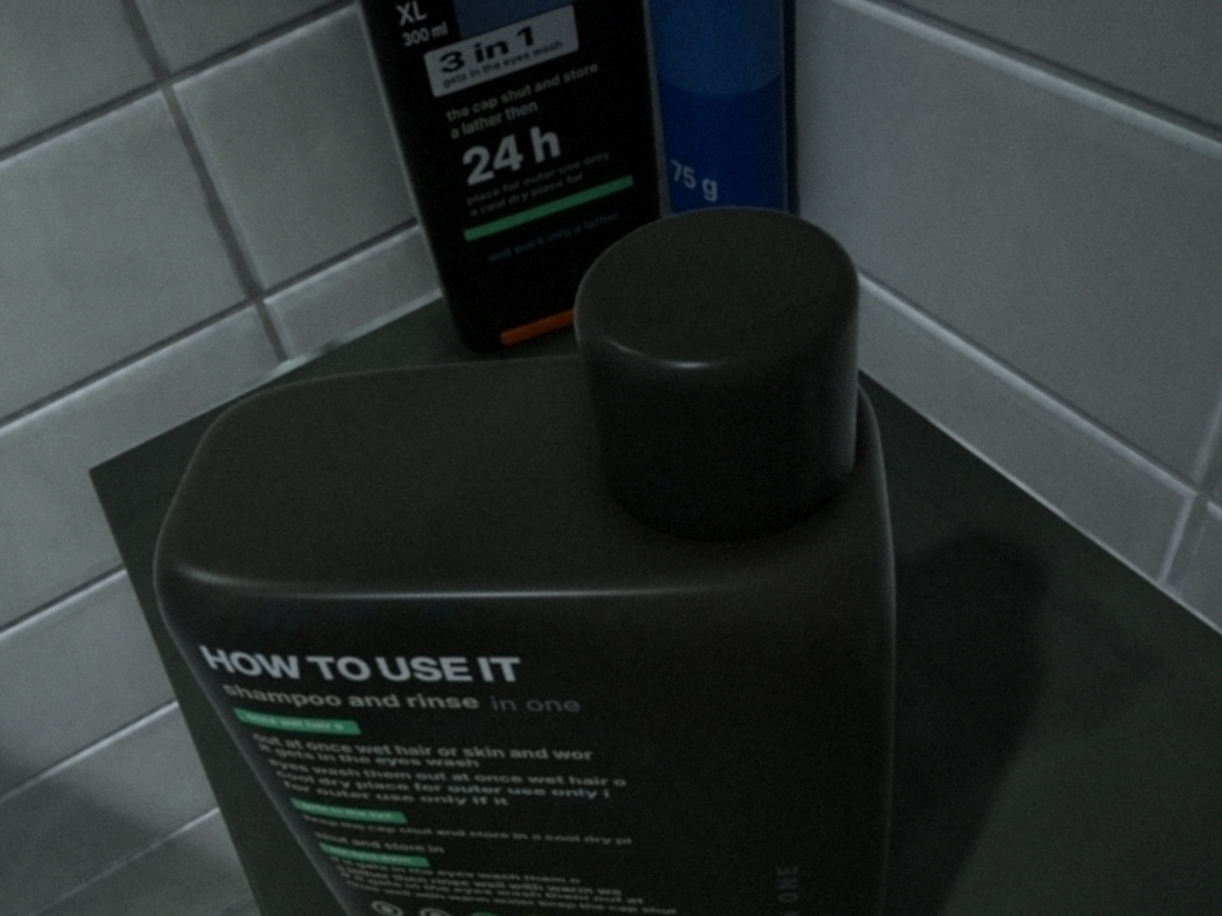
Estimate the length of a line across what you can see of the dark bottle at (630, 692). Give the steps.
True size ≈ 7.6 cm
Edges: (204, 692), (893, 692)
Apparent size = 893 − 204 = 689 px
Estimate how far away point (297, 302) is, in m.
0.38
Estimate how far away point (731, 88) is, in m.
0.28
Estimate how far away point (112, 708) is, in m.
0.45
